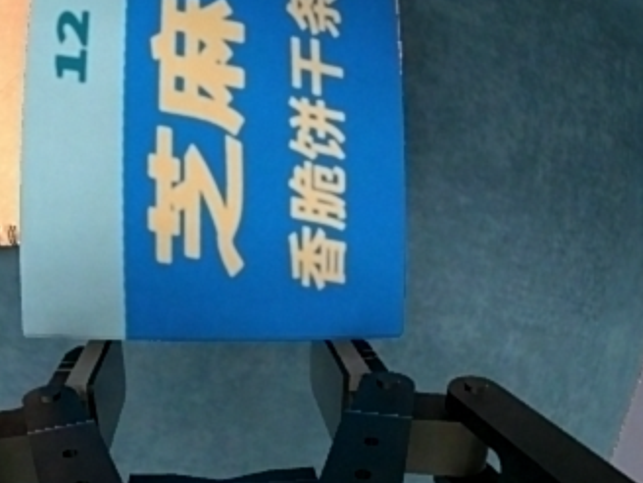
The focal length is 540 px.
Between the blue cookie box located at column 167, row 53 and the spot at pixel column 494, row 81, the one that comes first in depth is the blue cookie box located at column 167, row 53.
The camera's distance to the spot at pixel column 296, row 472 comes out to 8.4 centimeters.
Relative to the camera, the spot at pixel column 271, row 93 sits at a depth of 12.5 centimeters.
The distance from the spot at pixel column 271, row 303 to the blue cookie box located at column 167, row 53 is 6.5 centimeters.
For the spot at pixel column 271, row 303 versus the spot at pixel column 467, row 452, closer to the camera is the spot at pixel column 467, row 452.
The camera's distance to the spot at pixel column 308, row 336 comes out to 13.0 centimeters.
The z-distance from the camera to the spot at pixel column 46, row 144 is 11.5 centimeters.
